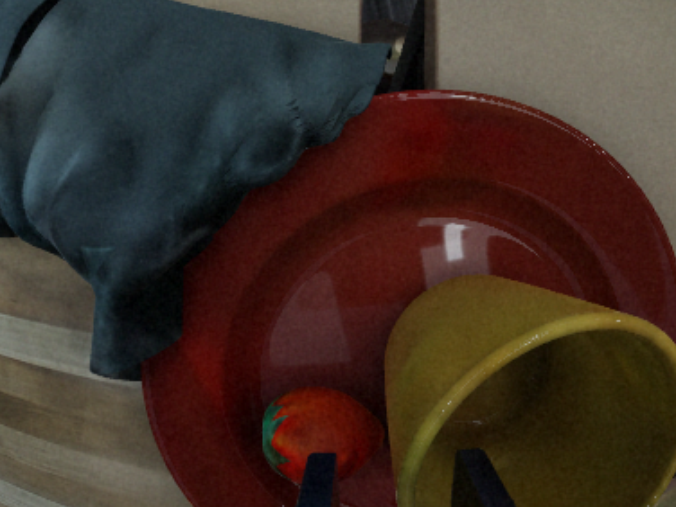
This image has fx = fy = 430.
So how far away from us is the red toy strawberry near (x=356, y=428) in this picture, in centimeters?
Roughly 15.9 centimeters

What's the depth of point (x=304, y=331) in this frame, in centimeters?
Roughly 19.0 centimeters

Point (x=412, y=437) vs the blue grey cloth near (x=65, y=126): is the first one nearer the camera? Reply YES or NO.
YES

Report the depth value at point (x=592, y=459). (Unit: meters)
Roughly 0.125 meters

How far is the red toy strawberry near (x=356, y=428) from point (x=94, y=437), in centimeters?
Roughly 15.9 centimeters

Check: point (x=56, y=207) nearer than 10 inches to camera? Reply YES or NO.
YES

